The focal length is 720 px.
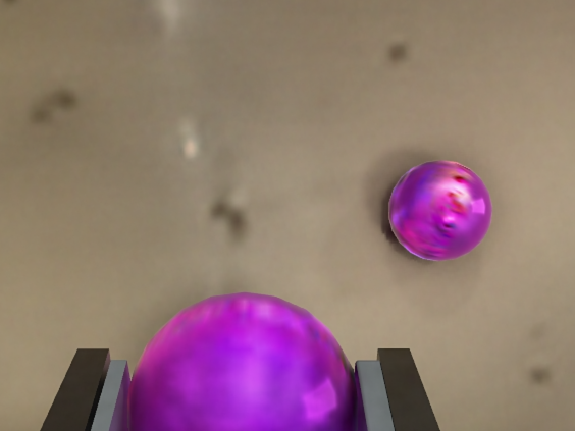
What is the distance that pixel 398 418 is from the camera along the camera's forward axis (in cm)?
8.2

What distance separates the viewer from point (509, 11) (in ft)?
0.77

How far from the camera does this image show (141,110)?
0.22 meters

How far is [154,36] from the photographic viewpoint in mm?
225

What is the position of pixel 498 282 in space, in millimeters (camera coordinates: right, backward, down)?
(67, -231, 21)

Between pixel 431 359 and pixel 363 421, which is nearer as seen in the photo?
pixel 363 421

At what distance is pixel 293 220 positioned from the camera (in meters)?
0.23

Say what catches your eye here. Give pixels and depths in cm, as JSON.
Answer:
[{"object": "purple bead", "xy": [262, 364], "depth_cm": 8.1}]

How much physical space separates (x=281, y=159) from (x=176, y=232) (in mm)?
40

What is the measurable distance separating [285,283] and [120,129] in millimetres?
70

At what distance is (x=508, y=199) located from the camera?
232mm

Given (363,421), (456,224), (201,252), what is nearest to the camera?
(363,421)

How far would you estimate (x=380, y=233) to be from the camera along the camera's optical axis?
22.8 centimetres

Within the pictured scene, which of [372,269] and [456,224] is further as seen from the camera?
[372,269]

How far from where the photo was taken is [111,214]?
0.22m

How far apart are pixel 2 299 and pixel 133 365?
4.5cm

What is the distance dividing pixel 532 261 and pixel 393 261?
45 millimetres

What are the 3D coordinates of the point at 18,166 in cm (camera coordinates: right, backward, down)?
(-8.2, -22.0, -1.5)
